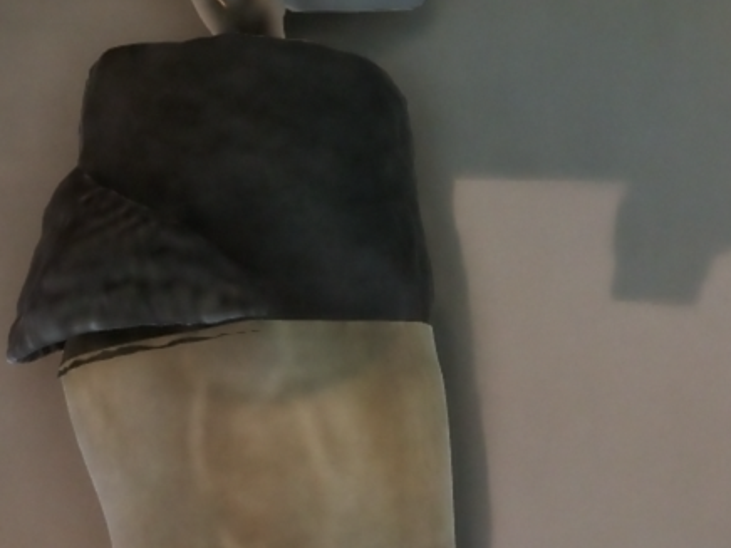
the point at 371,516 z-depth: 11.1 cm.
line length the point at 721,61 to the point at 492,431: 8.2 cm.
distance from camera to the point at 721,61: 16.5 cm.
the point at 31,160 depth estimate: 16.0 cm.
the point at 597,299 camera distance: 16.4 cm.
Euclidean the point at 371,516–the point at 597,299: 7.3 cm.
measured distance the point at 673,116 to the point at 31,160: 12.1 cm.
the point at 492,431 distance to camera: 16.4 cm.
